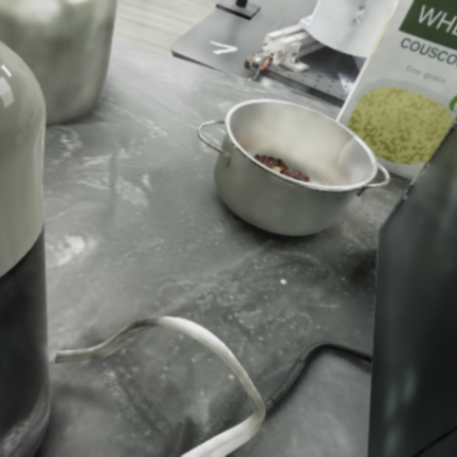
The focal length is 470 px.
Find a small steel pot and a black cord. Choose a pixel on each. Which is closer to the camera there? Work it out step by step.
Small steel pot: at (311, 141), depth ≈ 41.0 cm
Black cord: at (314, 346), depth ≈ 28.5 cm
Compare the depths: 28.5 < 41.0
Closer: black cord
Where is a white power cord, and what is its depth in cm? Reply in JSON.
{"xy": [197, 331], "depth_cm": 19.2}
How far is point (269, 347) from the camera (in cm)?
28.3
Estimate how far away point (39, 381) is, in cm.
18.0
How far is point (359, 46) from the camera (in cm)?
85.0
